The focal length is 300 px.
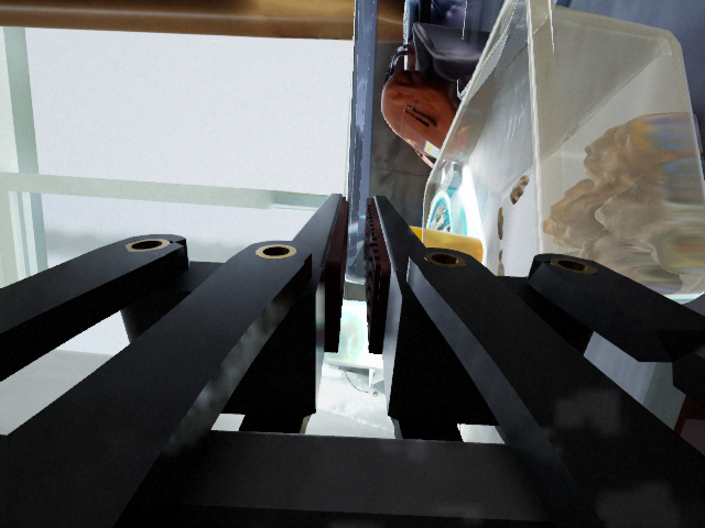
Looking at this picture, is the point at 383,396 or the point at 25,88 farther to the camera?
the point at 25,88

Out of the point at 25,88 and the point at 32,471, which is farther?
the point at 25,88

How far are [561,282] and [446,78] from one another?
1.555 ft

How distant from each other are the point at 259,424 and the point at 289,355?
0.048ft

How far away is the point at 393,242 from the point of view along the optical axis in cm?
6.8

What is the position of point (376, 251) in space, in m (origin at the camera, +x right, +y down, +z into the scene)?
(0.005, -0.003, 0.066)

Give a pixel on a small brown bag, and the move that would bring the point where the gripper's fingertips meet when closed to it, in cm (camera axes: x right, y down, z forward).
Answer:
(412, 101), offset (9.0, -23.1, 33.9)

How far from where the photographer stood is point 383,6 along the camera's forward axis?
635mm

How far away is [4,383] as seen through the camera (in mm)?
886

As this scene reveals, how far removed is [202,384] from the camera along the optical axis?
0.85 inches

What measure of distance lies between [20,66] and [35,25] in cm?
38.4

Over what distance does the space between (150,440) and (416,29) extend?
1.818 ft

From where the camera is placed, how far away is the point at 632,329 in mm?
33

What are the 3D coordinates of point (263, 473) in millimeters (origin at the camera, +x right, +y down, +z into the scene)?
(-6, 14, 21)

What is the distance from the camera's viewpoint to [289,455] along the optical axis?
2.2 cm

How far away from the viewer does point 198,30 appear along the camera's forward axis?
74.0cm

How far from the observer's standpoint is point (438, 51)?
410 millimetres

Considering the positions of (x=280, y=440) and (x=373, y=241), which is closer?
(x=280, y=440)
